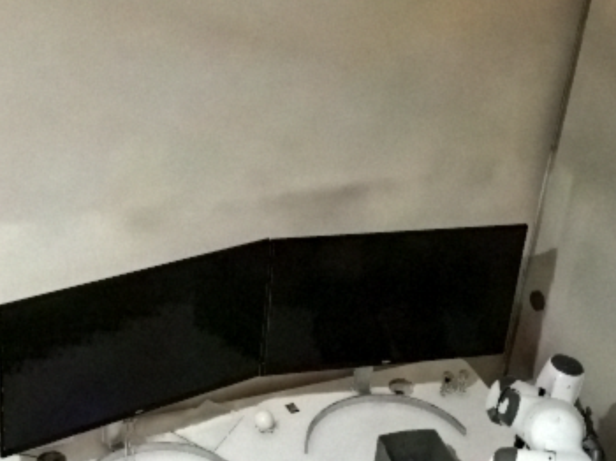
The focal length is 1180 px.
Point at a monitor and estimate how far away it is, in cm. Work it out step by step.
Position in the image: (338, 326)
Edge pixels: (260, 347), (506, 333)
Size in the image = √((506 - 260)² + (347 - 333)²) = 246 px
Real size ≈ 61.1 cm
Distance = focal length × real size / size in the image = 1180 × 61.1 / 246 = 293.1 cm
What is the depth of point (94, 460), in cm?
269.9
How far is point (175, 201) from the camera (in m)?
2.605
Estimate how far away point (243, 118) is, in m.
2.580
